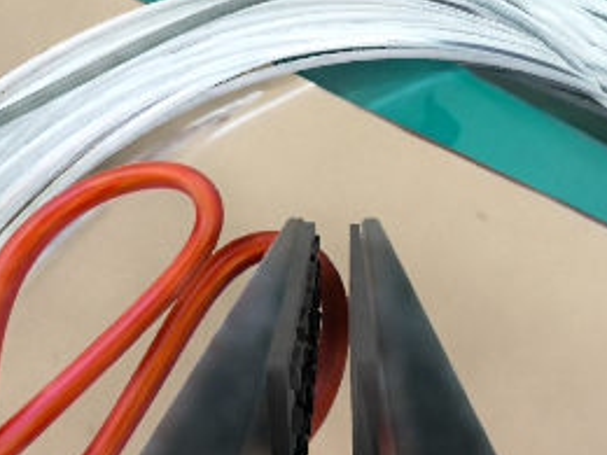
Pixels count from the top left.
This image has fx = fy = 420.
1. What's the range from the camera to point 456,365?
It's 14.3 cm away.
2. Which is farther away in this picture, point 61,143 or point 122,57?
Point 61,143, it's more distant.
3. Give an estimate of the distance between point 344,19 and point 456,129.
Looks like 6.1 cm.
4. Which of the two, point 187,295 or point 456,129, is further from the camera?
Point 456,129 is further away.
